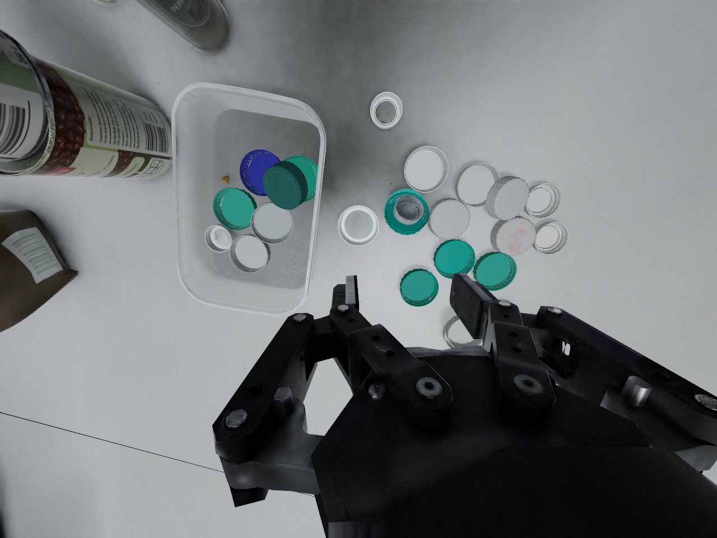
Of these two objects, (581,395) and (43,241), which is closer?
(581,395)

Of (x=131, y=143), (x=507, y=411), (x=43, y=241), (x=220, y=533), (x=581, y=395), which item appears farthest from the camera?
(x=220, y=533)

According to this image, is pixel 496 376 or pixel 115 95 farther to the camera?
pixel 115 95

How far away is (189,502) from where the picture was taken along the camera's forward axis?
0.407 m

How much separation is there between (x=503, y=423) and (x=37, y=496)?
2.305 feet

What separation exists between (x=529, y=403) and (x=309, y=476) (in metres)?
0.056

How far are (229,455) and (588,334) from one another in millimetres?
123

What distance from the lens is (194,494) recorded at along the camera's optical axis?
0.402 metres

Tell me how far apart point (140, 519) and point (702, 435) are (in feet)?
2.158

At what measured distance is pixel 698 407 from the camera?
0.071 m

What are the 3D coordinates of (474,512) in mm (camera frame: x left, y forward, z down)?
(-15, 35, 32)

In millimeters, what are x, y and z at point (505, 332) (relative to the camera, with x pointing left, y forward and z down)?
(-51, 94, 22)

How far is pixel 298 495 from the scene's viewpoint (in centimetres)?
39.5

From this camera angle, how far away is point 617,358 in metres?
0.088

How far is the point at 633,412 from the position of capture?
0.078 m

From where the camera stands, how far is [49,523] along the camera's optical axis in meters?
0.432

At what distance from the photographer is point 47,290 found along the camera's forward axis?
0.270 metres
